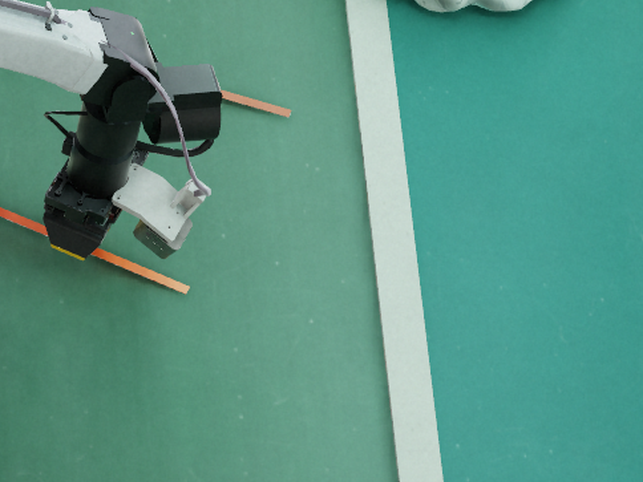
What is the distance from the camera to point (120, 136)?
4.204m

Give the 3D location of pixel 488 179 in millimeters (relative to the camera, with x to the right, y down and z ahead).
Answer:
(161, -59, 4464)

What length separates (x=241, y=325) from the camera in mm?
4331

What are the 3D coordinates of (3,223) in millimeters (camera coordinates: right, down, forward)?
(-304, -16, 4394)

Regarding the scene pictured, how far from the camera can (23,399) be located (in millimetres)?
4253

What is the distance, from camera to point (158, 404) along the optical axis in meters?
4.261

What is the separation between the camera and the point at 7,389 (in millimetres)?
4259

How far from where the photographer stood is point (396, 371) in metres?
4.296

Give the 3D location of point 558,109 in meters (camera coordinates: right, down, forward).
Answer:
(0.233, -0.129, 4.533)

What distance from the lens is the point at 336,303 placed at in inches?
171.56

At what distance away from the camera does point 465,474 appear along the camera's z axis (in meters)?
4.220

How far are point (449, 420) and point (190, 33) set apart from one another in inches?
21.57

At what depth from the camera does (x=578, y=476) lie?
4229 mm
